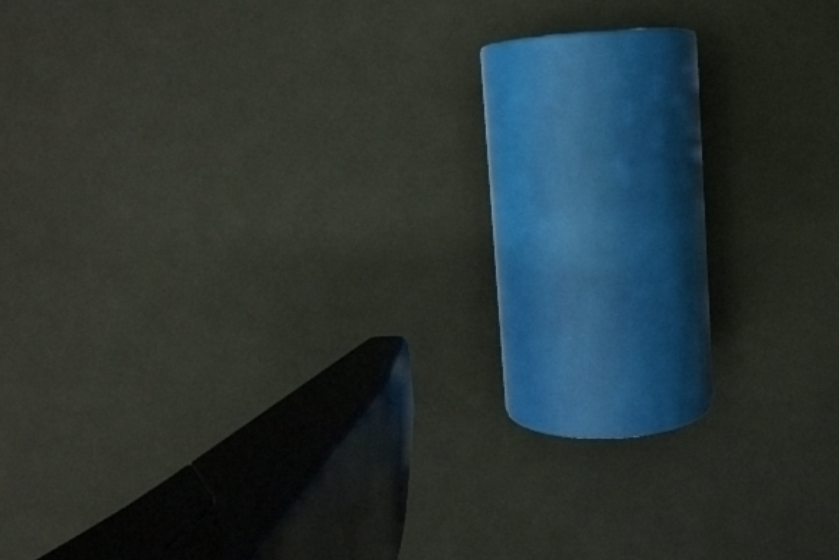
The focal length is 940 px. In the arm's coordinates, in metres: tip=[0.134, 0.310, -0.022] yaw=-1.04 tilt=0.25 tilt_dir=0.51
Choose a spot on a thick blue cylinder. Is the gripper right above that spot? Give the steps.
Thick blue cylinder: pixel (642, 264)
Spot straight below the gripper: (608, 322)
Offset right in the picture ≈ 0.005 m
Offset up in the picture ≈ 0.007 m
Picture right, in the arm's axes = (cos(yaw), sin(yaw)) = (cos(-1.04), sin(-1.04)) = (0.506, -0.862)
Picture up, in the arm's axes = (-sin(yaw), cos(yaw)) = (0.862, 0.506)
Move = offset right × picture right + offset up × picture up = 0.005 × (0.506, -0.862) + 0.007 × (0.862, 0.506) = (0.009, -0.001) m
New position = tip + move = (0.134, 0.310) + (0.009, -0.001) = (0.143, 0.309) m
Distance to move = √(0.009² + (-0.001)²) = 0.009 m
Lined up (within 0.02 m)? 0.009 < 0.02, so yes
